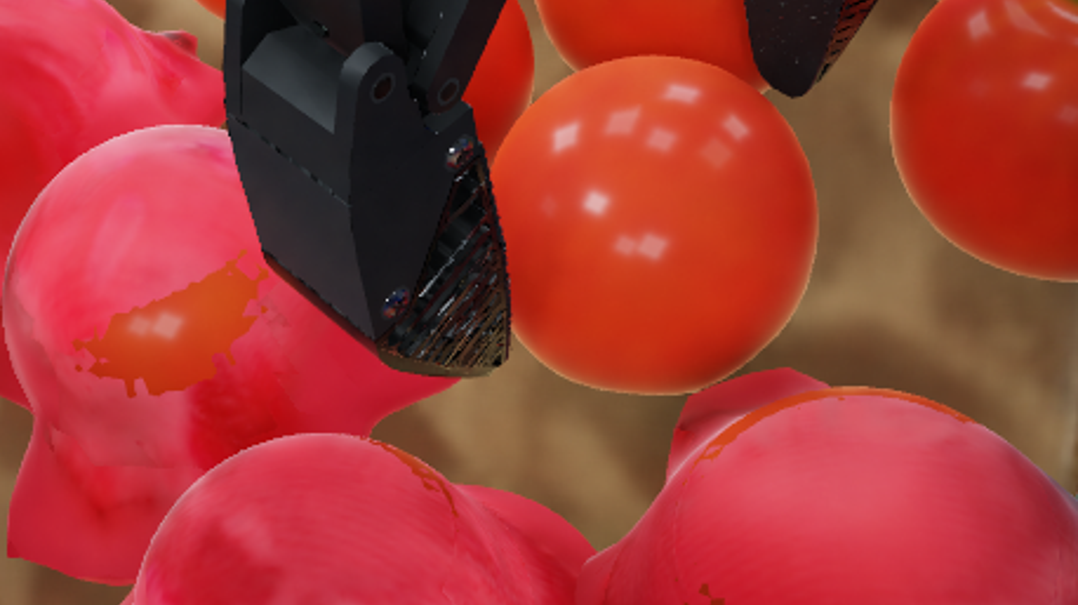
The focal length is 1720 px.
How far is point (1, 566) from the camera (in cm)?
32.8
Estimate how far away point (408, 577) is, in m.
0.251
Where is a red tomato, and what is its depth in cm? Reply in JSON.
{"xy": [631, 229], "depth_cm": 28.8}
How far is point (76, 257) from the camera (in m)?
0.297
